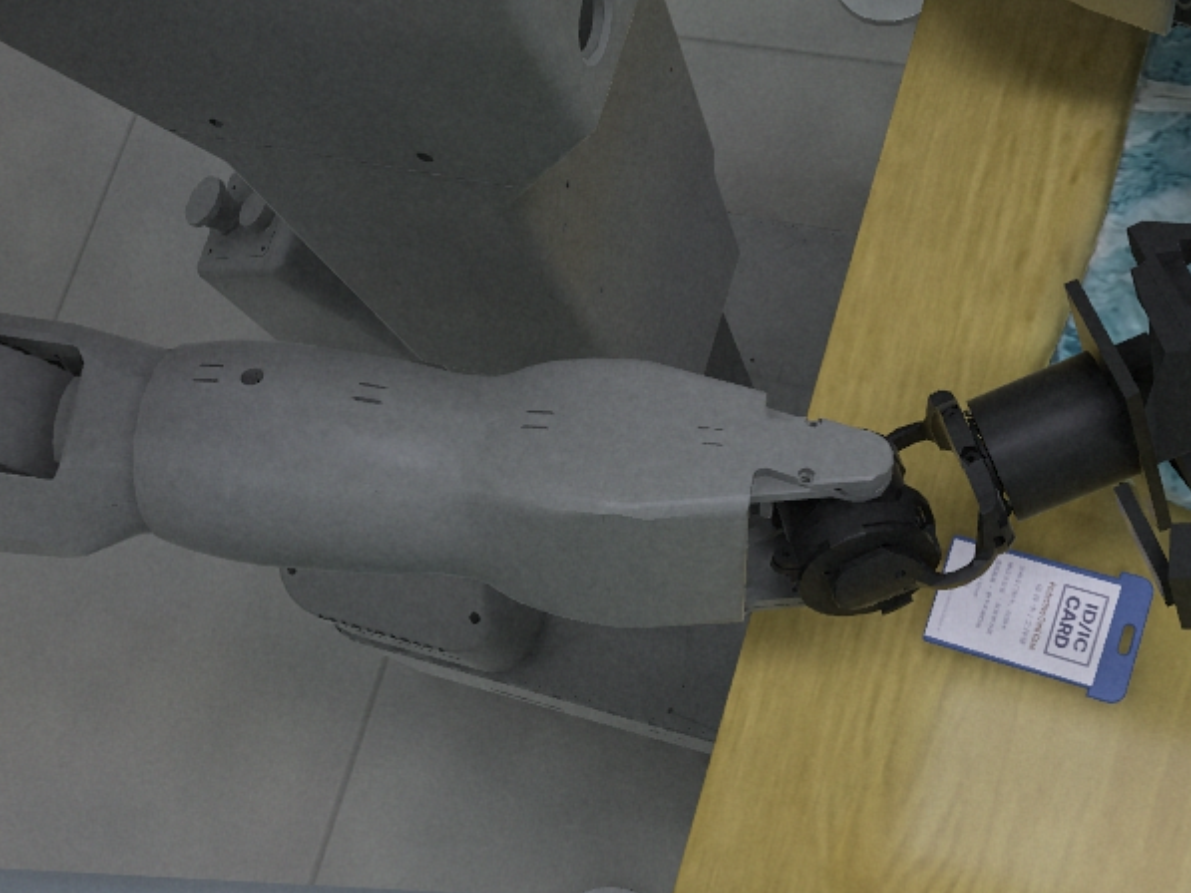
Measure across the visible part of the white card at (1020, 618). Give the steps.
Actual span ≈ 5.3 cm
Edge pixels: (1008, 659), (1037, 562)
Span in pixels = sqrt((1037 - 1008)^2 + (659 - 562)^2) = 101 px
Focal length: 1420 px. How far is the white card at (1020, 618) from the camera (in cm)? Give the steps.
Distance = focal length * actual span / span in pixels = 1420 * 5.3 / 101 = 74.5 cm
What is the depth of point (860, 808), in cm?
72.9
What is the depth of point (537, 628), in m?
1.31
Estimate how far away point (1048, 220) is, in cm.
78.7
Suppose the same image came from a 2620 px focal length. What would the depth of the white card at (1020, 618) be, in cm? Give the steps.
Distance = focal length * actual span / span in pixels = 2620 * 5.3 / 101 = 137.5 cm
